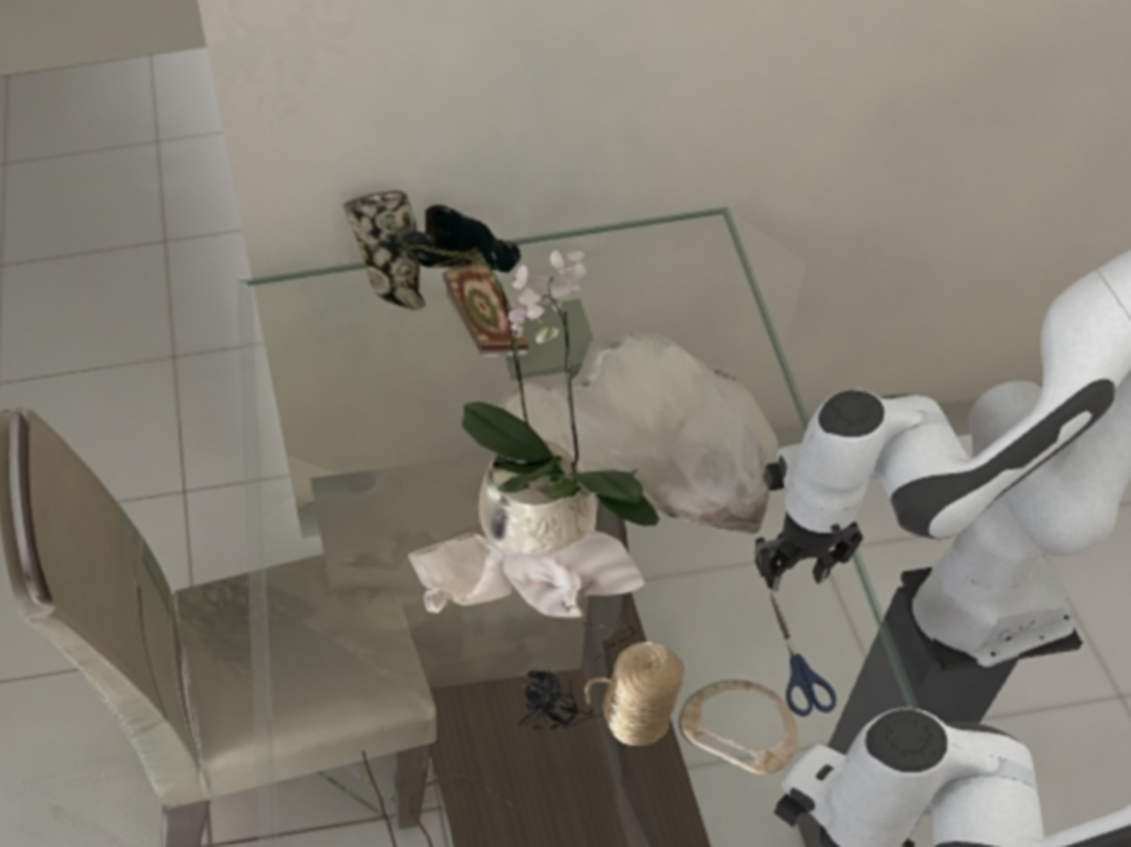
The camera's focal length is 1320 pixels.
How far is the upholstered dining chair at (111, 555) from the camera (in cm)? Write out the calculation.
Physical size ≈ 75.1 cm
Opposite edges: (29, 408), (242, 789)
Size in pixels = √((242 - 29)² + (789 - 408)²) = 436 px
Distance from the camera = focal length × physical size / size in pixels = 1320 × 75.1 / 436 = 227.4 cm
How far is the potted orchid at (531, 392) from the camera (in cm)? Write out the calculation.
Physical size ≈ 43.0 cm
Opposite edges: (494, 267), (575, 541)
Size in pixels = √((575 - 494)² + (541 - 267)²) = 286 px
Distance from the camera = focal length × physical size / size in pixels = 1320 × 43.0 / 286 = 198.5 cm
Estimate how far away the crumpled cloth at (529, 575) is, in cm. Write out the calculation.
Physical size ≈ 33.8 cm
Opposite edges: (420, 577), (640, 574)
Size in pixels = √((640 - 420)² + (577 - 574)²) = 220 px
Distance from the camera = focal length × physical size / size in pixels = 1320 × 33.8 / 220 = 202.8 cm
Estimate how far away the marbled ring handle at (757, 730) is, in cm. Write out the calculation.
Physical size ≈ 16.2 cm
Opposite edges: (690, 696), (795, 749)
Size in pixels = √((795 - 690)² + (749 - 696)²) = 118 px
Distance from the camera = focal length × physical size / size in pixels = 1320 × 16.2 / 118 = 181.2 cm
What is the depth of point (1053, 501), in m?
1.606
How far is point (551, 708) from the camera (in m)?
1.914
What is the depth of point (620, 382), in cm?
215.7
